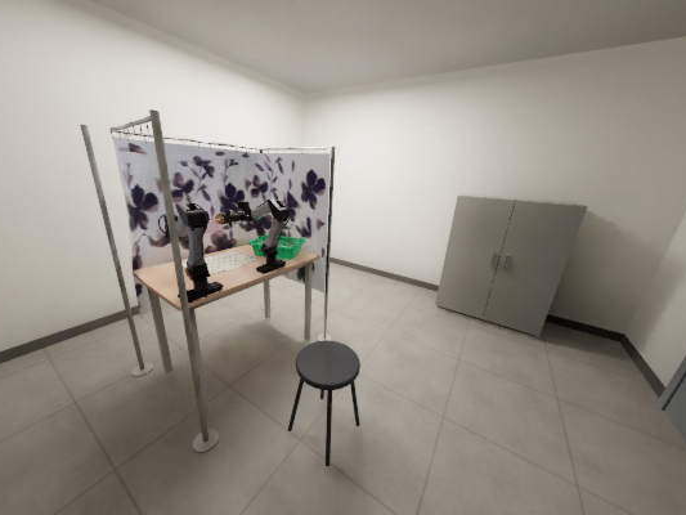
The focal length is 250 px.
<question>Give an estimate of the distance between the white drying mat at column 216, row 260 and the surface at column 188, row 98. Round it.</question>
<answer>1.7 metres</answer>
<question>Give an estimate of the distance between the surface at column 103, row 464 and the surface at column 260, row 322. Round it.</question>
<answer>1.3 metres</answer>
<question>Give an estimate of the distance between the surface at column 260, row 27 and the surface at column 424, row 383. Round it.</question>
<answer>2.9 metres</answer>
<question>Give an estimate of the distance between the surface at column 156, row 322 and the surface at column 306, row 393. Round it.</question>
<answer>1.0 metres</answer>
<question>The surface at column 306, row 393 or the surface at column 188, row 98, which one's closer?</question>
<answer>the surface at column 306, row 393</answer>
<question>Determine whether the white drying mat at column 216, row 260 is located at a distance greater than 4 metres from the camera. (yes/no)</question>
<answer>no</answer>
